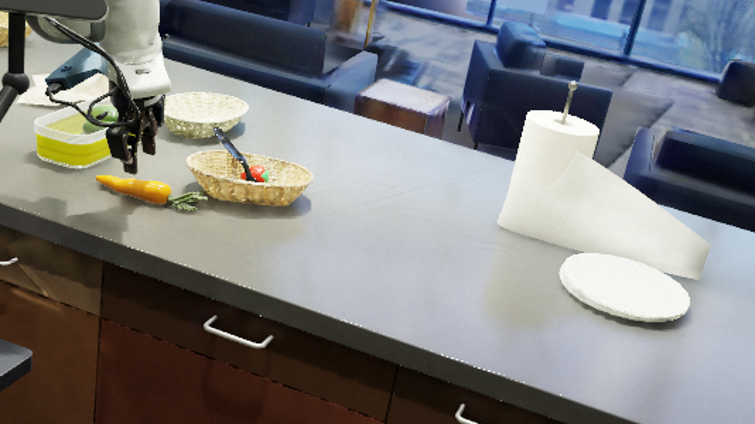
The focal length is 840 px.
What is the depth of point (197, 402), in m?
1.35
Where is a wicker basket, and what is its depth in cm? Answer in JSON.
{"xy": [219, 168], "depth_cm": 156.4}
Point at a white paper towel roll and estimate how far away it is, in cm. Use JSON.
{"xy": [580, 221], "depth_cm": 161.3}
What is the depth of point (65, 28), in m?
1.12
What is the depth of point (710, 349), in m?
1.36
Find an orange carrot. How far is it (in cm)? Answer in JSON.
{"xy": [161, 190], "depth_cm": 141.5}
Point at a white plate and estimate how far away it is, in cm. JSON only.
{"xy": [648, 300], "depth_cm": 146.1}
